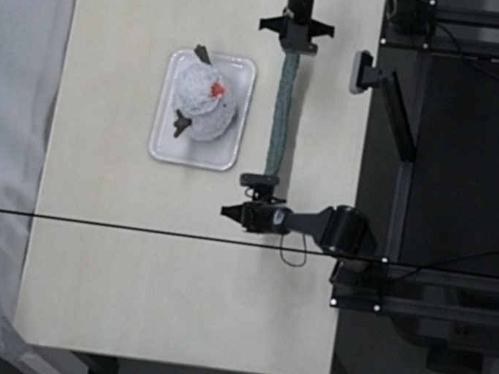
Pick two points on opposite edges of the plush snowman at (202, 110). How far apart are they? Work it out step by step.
True size ≈ 18.4 cm
Opposite edges: (200, 140), (208, 56)
Size in pixels = √((208 - 200)² + (140 - 56)²) = 84 px
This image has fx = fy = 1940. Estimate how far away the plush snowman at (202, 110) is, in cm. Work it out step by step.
Depth = focal length × true size / size in pixels = 1940 × 18.4 / 84 = 425.0 cm
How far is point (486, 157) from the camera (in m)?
4.215
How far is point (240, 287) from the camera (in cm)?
421.3
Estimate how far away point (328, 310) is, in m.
4.169
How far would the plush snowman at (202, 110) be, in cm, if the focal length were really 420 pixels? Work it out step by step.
Depth = focal length × true size / size in pixels = 420 × 18.4 / 84 = 92.0 cm
